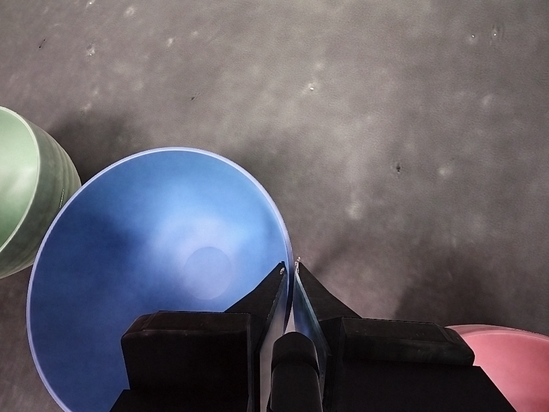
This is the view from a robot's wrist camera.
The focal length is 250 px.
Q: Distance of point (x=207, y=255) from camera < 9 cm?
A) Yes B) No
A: B)
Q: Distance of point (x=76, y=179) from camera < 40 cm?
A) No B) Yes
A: B)
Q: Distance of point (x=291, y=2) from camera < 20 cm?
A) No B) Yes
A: A)
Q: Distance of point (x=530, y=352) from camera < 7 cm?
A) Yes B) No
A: B)
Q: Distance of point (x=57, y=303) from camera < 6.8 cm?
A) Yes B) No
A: B)
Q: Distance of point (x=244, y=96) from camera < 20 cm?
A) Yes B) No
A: B)
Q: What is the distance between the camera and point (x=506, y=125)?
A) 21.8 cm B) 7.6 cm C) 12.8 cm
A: A)
